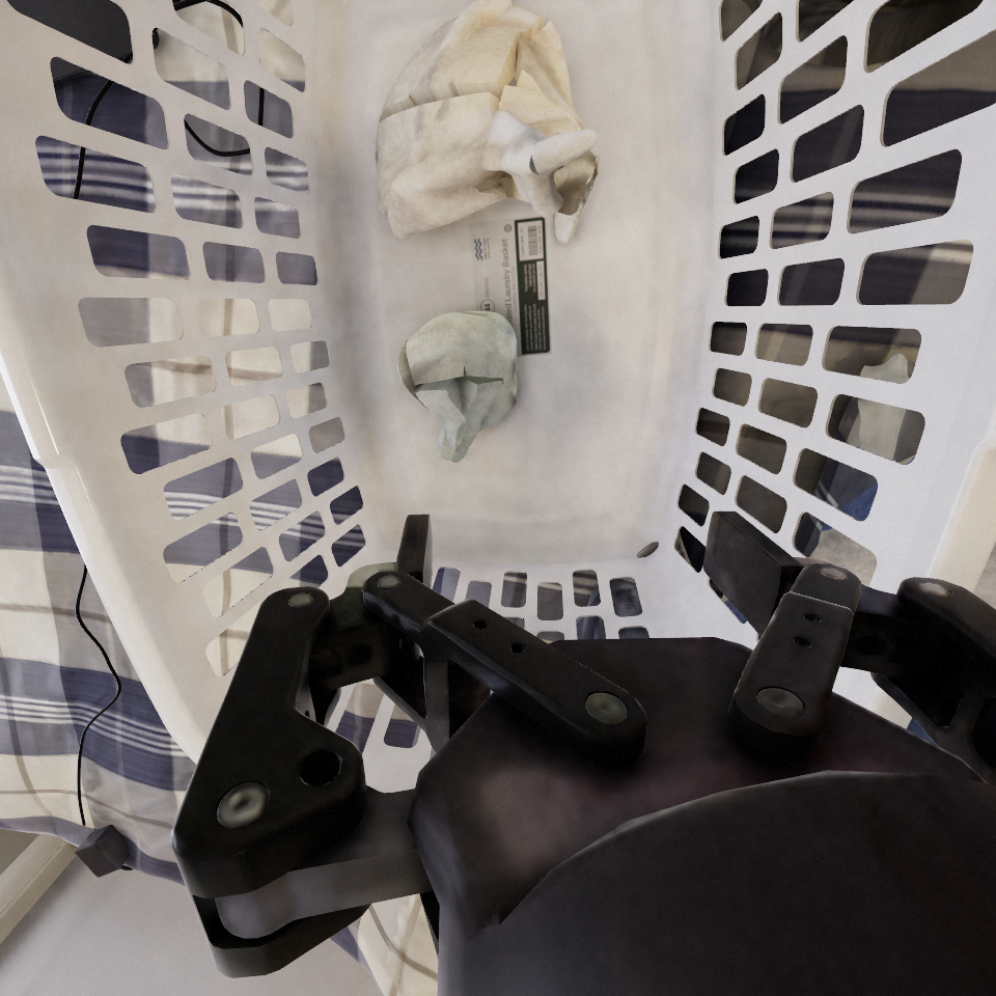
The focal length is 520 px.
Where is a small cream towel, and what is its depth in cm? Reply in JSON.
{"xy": [538, 160], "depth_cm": 27.6}
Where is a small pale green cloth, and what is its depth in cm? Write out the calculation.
Location: (471, 375)
Endpoints: (438, 315), (492, 425)
Apparent span = sqrt((492 - 438)^2 + (425 - 315)^2) = 123 px
Real span: about 10.1 cm
Depth = focal length * real span / apparent span = 520 * 10.1 / 123 = 42.7 cm
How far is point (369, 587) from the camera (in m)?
0.114
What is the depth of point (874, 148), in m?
0.239
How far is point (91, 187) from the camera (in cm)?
47.1
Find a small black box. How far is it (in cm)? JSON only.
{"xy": [108, 840], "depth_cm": 74.8}
